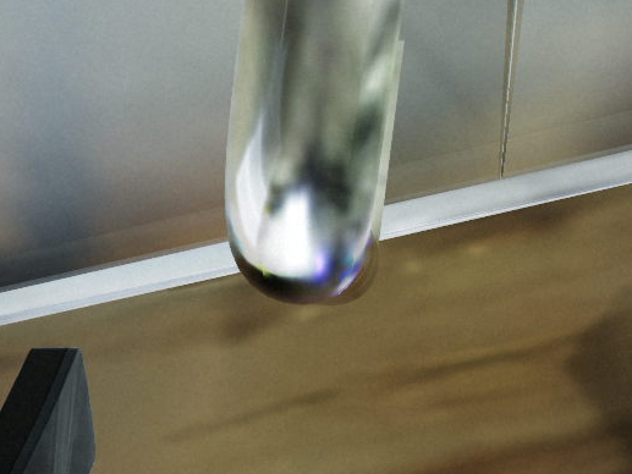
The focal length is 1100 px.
the spot at (614,222) distance from viewpoint ... 1.2 meters
the spot at (562,314) distance to camera ... 1.2 meters
the spot at (289,194) vs the spot at (510,314) farther ... the spot at (510,314)
the spot at (122,459) / the spot at (614,222) distance ... 0.6 meters
the spot at (98,393) camera depth ... 1.3 meters
the spot at (122,459) camera range ... 1.3 meters
